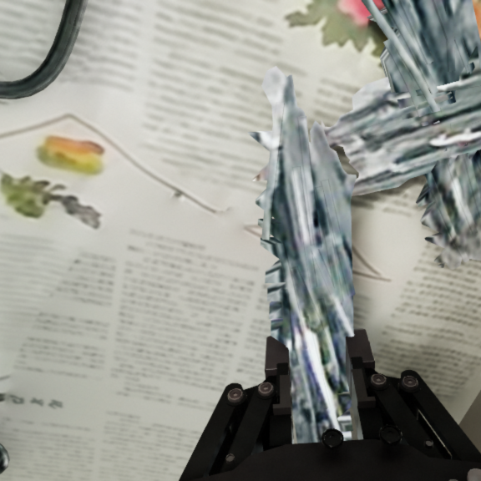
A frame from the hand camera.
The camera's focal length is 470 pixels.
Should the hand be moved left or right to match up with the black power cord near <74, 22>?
Left.
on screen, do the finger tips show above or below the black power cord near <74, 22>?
Below.
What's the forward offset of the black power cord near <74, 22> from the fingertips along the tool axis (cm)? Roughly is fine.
3 cm.
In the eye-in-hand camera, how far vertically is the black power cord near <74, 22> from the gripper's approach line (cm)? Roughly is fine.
Up: 11 cm.
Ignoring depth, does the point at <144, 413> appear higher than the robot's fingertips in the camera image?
No.
